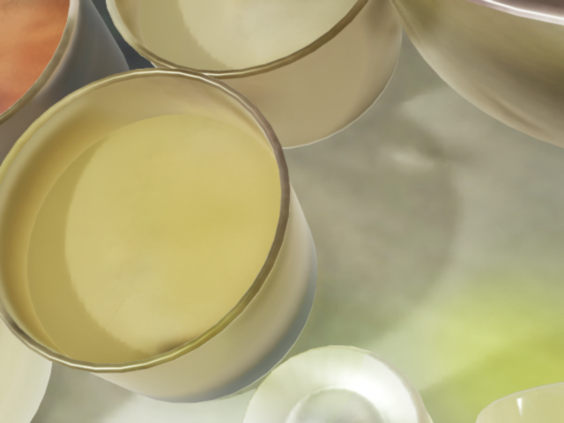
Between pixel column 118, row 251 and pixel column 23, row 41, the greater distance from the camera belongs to pixel column 23, row 41.
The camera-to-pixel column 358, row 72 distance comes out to 42.4 centimeters.
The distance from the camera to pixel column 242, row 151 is 40.7 centimeters.
